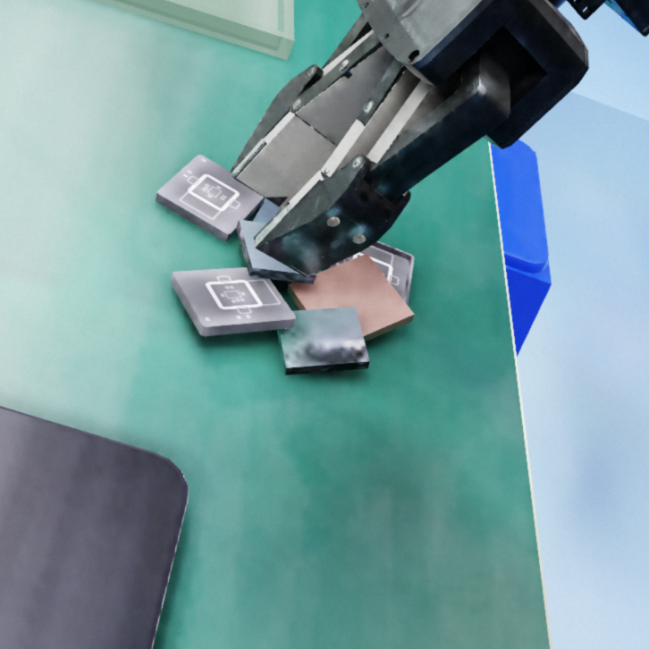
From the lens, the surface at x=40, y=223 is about 0.372 meters away.
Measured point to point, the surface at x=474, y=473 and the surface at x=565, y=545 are 1.151 meters apart.
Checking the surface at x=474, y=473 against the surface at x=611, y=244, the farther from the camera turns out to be the surface at x=611, y=244.
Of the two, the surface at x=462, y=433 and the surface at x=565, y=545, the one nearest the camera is the surface at x=462, y=433.
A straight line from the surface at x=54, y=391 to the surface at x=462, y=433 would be 0.157 meters long.
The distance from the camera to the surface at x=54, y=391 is 0.320 meters.
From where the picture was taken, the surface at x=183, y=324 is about 0.362 meters away.
